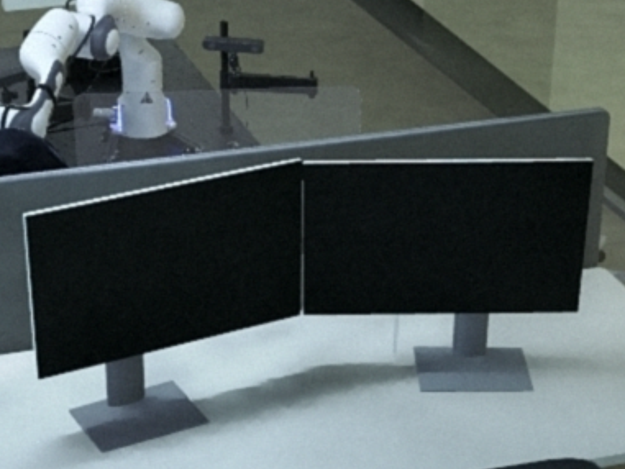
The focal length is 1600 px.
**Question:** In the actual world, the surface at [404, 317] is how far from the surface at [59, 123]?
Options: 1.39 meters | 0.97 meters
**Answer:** 1.39 meters

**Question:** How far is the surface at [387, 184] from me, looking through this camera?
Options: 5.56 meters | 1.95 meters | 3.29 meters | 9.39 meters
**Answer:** 3.29 meters

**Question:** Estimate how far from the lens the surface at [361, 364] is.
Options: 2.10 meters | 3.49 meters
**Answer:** 3.49 meters

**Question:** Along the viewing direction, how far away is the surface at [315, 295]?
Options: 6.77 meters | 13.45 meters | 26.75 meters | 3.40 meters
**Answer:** 3.40 meters

